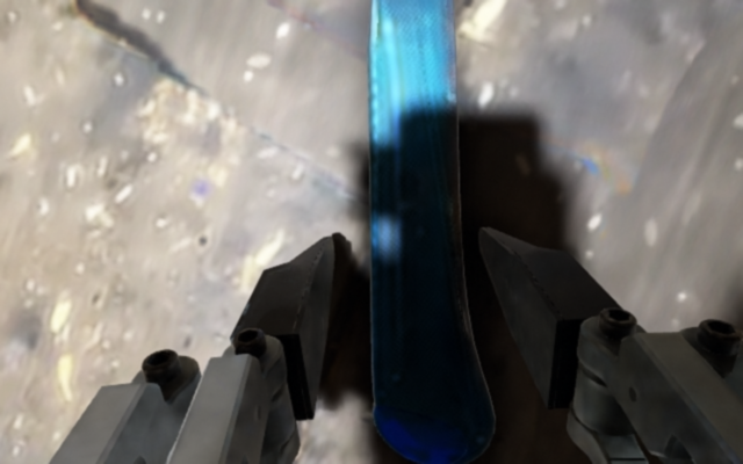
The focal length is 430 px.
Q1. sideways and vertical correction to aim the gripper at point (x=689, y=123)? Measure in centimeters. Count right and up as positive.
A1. [+9.2, +3.3]

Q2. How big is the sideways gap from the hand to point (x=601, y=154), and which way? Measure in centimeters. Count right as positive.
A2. +6.4

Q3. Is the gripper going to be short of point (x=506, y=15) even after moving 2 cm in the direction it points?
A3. yes

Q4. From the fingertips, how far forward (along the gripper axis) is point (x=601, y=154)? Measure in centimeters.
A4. 1.7

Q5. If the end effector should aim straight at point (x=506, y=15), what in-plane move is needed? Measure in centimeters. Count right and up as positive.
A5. [+3.3, +6.5]

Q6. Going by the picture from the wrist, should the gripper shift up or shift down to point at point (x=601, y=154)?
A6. up

